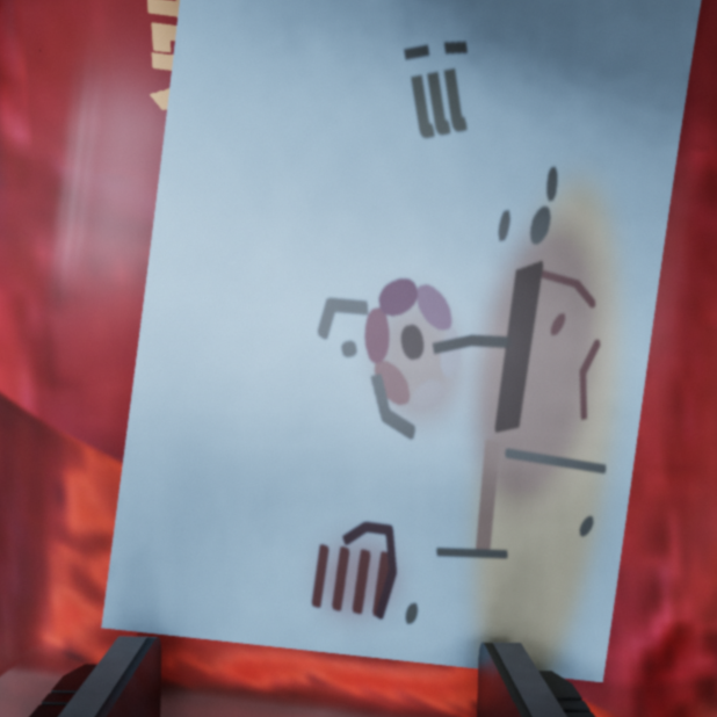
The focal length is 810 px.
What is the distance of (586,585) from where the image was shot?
14.9 centimetres

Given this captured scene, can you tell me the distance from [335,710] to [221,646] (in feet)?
0.080

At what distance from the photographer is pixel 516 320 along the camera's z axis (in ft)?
0.484

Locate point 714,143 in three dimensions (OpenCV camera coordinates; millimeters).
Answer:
(66, -40, 149)

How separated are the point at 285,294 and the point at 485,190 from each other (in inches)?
1.60

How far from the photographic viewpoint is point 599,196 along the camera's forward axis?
0.147 m

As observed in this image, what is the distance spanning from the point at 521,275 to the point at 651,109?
0.125 ft

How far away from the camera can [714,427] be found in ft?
0.497

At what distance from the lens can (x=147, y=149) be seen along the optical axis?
5.78 inches

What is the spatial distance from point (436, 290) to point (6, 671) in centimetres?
10.5

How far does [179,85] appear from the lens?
0.144m

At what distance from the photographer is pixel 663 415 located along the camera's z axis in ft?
0.491

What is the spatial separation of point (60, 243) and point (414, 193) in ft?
0.213

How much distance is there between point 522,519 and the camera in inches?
5.83

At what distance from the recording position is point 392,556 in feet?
0.484

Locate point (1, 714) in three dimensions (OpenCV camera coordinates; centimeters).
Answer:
(-6.6, 6.6, 15.1)

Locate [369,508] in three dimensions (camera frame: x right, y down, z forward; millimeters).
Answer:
(2, 27, 147)

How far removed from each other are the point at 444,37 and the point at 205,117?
4.5 centimetres
